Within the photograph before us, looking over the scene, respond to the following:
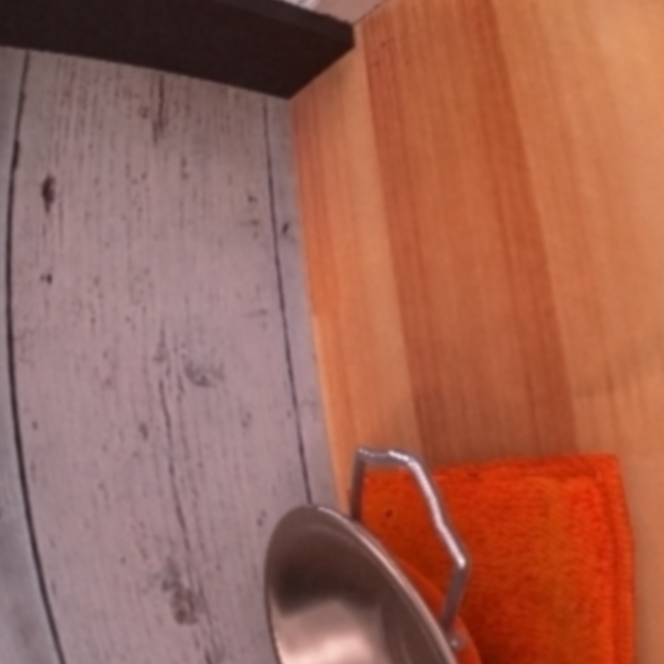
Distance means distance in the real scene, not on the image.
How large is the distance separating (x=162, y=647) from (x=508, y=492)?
12.8 centimetres

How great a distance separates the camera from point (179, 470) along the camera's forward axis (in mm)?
214

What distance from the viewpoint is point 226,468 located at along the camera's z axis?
8.85 inches

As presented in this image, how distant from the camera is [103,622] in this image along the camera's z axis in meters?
0.182

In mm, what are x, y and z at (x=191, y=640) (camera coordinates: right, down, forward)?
(-54, 104, 197)

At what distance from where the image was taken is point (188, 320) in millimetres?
230

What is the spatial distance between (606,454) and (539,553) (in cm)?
3.4

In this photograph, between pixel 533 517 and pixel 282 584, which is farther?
pixel 282 584

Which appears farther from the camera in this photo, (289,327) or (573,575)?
(289,327)

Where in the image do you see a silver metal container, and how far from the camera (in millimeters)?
(325, 575), 179 millimeters

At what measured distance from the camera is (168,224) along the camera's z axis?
0.766ft

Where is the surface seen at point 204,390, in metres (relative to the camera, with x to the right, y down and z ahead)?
(-0.047, 0.020, 0.227)

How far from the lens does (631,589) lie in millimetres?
144

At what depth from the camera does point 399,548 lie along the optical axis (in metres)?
0.206

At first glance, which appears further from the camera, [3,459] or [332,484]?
[332,484]

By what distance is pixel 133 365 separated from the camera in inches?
8.38

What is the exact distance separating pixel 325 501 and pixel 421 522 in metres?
0.059

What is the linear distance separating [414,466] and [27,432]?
0.136 metres
